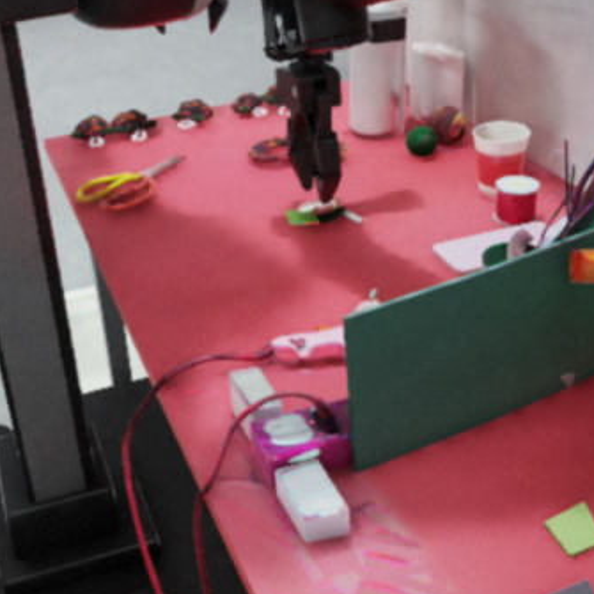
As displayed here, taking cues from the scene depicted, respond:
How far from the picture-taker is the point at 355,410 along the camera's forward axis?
794 millimetres

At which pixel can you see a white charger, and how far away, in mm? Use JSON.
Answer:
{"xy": [312, 509], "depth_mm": 750}

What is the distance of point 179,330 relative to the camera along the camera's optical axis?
101.8cm

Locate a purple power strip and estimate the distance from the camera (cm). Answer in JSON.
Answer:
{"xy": [332, 453], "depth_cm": 81.3}

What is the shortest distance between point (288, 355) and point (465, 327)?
0.204 m

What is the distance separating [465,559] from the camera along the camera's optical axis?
29.30 inches

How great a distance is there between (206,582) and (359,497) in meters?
0.158

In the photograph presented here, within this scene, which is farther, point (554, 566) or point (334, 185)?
point (334, 185)

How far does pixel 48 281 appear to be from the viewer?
43.39 inches

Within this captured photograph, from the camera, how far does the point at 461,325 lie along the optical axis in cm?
81.4

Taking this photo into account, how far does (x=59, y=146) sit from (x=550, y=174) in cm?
74.9

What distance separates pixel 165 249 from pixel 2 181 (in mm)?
237

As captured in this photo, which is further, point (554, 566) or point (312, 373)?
point (312, 373)

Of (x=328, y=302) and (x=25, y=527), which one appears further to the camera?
(x=25, y=527)

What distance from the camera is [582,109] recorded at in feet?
3.946

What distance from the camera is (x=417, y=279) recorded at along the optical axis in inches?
43.01

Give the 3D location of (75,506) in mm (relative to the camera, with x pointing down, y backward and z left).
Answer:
(281, -1261, 298)

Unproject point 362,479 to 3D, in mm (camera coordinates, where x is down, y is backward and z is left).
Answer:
(154, -819, -54)

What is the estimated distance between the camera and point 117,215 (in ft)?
4.138
